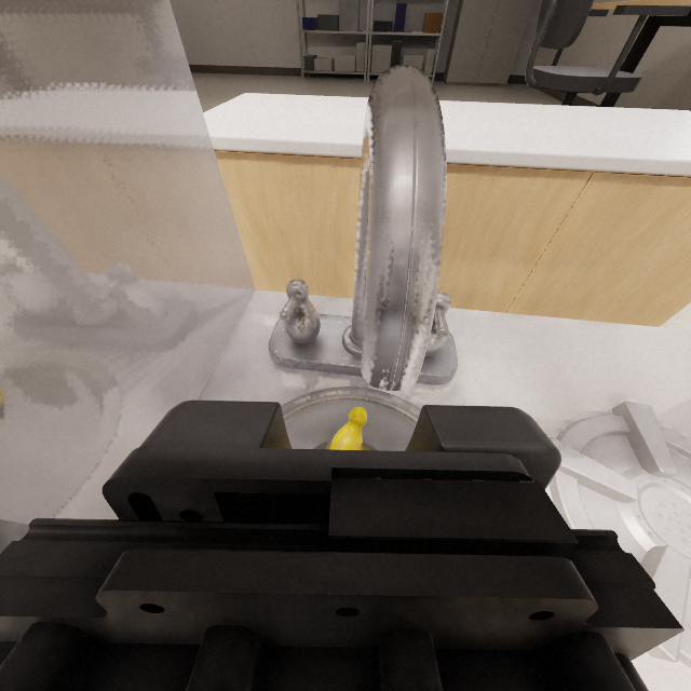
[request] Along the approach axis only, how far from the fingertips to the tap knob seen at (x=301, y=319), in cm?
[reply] 7.7 centimeters.
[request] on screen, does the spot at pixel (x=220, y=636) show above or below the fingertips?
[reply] The spot at pixel (x=220, y=636) appears below the fingertips in the picture.
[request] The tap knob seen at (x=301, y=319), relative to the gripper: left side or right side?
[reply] For the tap knob seen at (x=301, y=319), it's left.
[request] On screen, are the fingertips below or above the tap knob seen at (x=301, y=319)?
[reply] In the picture, the fingertips are below the tap knob seen at (x=301, y=319).
